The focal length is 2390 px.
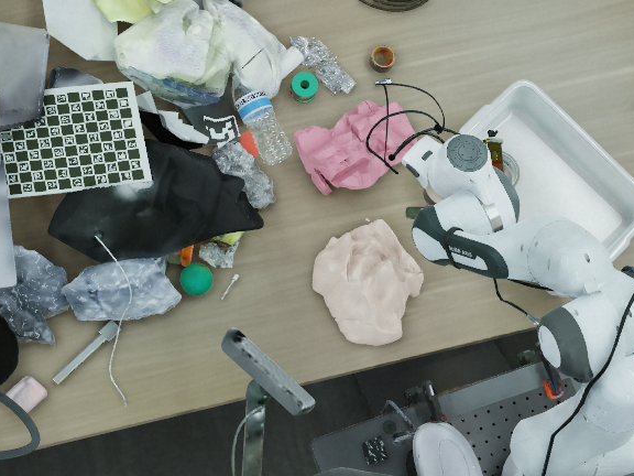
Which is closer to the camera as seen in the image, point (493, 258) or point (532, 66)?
point (493, 258)

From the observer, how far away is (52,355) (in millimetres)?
4287

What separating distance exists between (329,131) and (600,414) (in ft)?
3.129

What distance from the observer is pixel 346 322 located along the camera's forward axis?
4335 millimetres

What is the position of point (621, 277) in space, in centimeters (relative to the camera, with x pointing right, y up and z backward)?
(46.5, -6.0, -365.1)

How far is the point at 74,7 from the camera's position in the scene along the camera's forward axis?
174.00 inches

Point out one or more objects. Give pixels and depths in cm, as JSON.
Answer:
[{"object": "plastic water bottle", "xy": [265, 126], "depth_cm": 438.7}, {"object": "black cloth", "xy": [131, 226], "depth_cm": 421.4}]

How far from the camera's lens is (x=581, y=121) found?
4524 mm

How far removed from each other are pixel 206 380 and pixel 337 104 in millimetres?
584

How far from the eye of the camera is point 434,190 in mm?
4015

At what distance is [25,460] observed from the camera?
492.9 centimetres

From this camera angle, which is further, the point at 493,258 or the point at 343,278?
the point at 343,278

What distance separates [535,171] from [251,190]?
21.36 inches

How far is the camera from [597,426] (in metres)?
3.714

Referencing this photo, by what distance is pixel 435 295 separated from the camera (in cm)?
440.1

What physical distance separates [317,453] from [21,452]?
52.0 cm

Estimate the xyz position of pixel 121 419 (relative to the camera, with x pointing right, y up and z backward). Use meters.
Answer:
(-0.349, -0.324, -4.272)
